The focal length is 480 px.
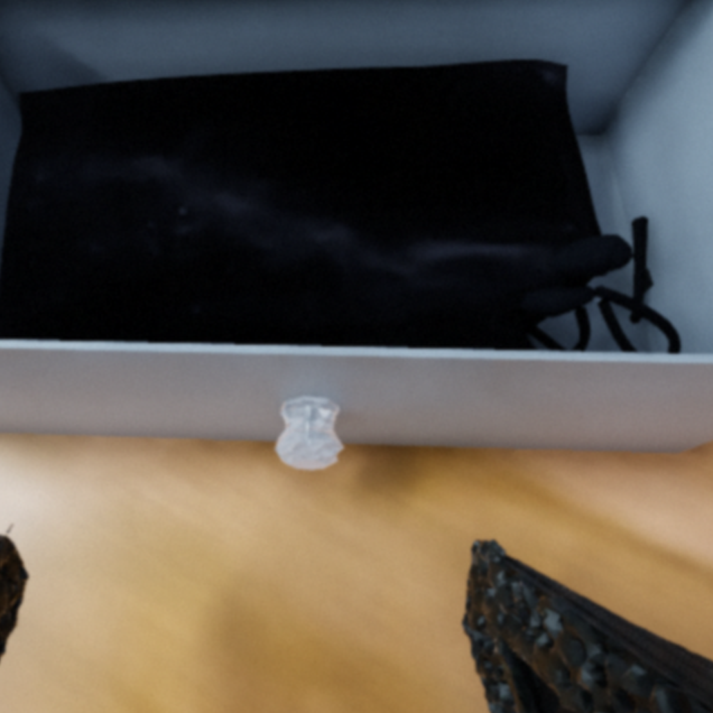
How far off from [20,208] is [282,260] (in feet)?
0.269

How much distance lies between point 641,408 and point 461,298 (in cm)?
5.1

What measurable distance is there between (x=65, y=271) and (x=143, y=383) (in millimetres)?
52

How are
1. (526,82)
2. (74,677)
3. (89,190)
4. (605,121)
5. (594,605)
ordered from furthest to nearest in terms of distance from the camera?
(605,121) > (526,82) > (89,190) > (74,677) > (594,605)

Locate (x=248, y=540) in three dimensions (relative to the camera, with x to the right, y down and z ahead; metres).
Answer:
(-0.033, 0.056, 0.131)

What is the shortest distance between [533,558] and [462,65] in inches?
5.94

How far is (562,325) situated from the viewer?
18.2 centimetres

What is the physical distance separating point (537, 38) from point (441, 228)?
0.315 ft

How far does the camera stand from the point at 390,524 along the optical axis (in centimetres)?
14.0

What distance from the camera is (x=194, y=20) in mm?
172

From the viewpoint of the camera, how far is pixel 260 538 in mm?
132

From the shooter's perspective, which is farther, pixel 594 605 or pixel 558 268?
pixel 558 268

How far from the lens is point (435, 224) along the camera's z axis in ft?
0.452

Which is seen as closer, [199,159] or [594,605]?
[594,605]

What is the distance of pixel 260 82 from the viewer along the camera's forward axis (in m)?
0.164

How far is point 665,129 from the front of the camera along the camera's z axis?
192 millimetres

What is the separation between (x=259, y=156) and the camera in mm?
145

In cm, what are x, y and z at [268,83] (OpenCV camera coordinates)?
(-3.0, -8.2, 16.3)

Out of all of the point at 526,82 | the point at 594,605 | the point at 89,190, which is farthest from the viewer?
the point at 526,82

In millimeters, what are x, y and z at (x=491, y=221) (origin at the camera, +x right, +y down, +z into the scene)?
(33, -32, 140)

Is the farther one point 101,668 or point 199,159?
point 199,159

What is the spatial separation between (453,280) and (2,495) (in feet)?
0.487

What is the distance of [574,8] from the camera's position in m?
0.186
